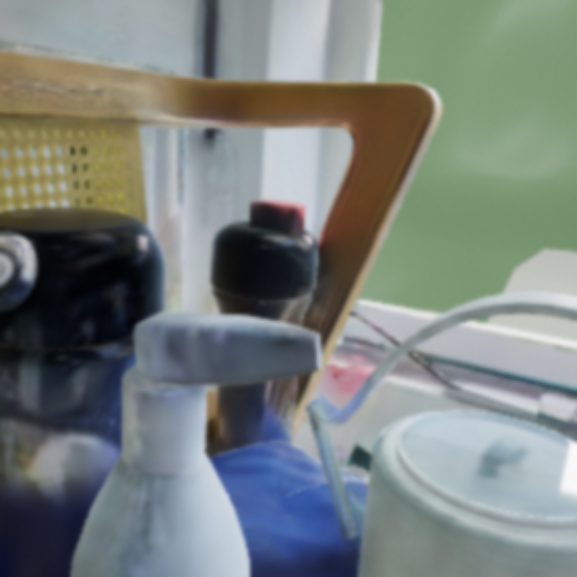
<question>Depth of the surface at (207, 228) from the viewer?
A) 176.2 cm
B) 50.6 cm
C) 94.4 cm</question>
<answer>C</answer>
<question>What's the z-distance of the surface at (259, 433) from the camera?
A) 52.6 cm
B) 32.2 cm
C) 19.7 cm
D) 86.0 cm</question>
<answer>A</answer>
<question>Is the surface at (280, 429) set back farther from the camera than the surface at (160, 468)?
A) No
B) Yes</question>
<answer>B</answer>
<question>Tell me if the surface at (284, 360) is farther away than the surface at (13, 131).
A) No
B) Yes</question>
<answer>A</answer>
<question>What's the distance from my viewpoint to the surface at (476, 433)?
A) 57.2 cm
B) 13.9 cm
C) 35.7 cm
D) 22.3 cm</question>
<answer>C</answer>
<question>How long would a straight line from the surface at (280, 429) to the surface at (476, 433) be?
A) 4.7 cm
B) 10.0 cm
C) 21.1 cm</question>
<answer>C</answer>
